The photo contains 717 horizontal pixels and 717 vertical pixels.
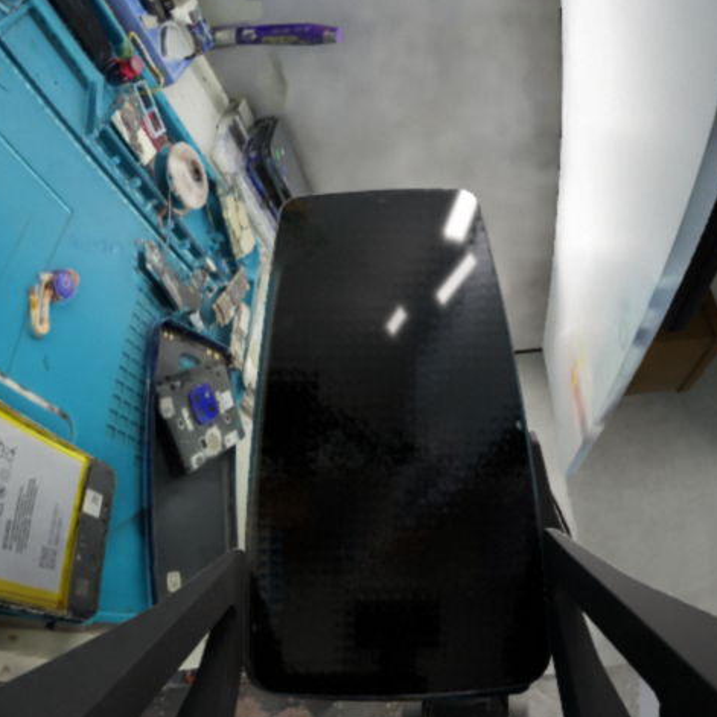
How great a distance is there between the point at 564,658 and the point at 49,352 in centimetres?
21.9

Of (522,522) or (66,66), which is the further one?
(66,66)

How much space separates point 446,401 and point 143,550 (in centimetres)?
18.5

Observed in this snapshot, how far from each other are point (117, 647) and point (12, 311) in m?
0.16

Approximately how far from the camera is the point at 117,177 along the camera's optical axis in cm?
23.0

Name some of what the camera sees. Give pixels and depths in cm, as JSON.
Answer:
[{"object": "black screen", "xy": [419, 387], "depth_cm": 12.7}, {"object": "blue fingerprint sensor", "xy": [63, 289], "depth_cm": 18.2}, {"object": "purple glue tube", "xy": [318, 35], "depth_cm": 27.3}]

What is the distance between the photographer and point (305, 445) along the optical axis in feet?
0.40

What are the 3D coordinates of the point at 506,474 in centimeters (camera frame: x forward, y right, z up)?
(11.3, 3.8, -2.9)

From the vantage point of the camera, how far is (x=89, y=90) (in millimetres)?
203

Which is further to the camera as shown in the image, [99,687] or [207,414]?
[207,414]

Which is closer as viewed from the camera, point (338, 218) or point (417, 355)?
point (417, 355)

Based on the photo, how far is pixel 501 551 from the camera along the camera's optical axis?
10.2 centimetres

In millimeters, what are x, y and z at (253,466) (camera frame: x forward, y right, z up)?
(119, -28, -28)

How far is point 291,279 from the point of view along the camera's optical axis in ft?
0.50

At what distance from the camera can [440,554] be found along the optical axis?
0.340 ft

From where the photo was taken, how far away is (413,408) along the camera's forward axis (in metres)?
0.12

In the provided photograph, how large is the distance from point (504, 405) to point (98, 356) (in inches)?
7.47

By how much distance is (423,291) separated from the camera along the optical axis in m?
0.14
